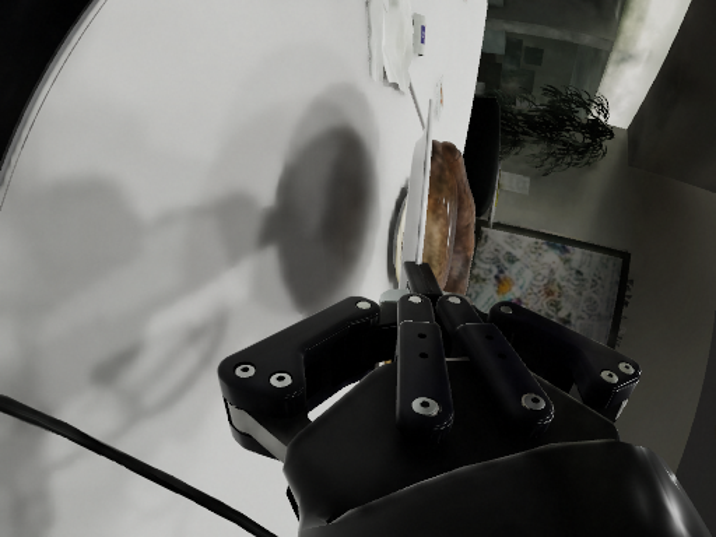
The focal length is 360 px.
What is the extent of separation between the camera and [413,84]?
1.235ft

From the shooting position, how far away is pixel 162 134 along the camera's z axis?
0.396 ft

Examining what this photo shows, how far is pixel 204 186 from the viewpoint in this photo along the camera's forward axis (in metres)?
0.149

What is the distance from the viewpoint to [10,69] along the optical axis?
0.179 metres

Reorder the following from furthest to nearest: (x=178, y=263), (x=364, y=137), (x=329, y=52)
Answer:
(x=364, y=137), (x=329, y=52), (x=178, y=263)

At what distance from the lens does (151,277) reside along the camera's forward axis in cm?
13.2

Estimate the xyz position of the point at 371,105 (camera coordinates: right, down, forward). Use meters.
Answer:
(0.012, -0.141, 0.288)

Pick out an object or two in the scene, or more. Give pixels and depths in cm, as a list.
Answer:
- white towel [397, 39]: 30.0 cm
- white plate [416, 232]: 17.2 cm
- sugar packet [420, 24]: 33.7 cm

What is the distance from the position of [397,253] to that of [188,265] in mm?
278

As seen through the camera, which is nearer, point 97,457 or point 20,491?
point 20,491

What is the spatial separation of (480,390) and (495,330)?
0.022 metres

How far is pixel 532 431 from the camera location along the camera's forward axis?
66 millimetres

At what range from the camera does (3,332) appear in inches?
2.88

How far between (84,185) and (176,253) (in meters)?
0.054

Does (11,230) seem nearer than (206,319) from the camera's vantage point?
Yes

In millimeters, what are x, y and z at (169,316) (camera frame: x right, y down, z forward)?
(-85, 22, 145)

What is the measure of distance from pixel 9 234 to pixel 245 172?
11.8 centimetres

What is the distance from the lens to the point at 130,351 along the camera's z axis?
0.127 m
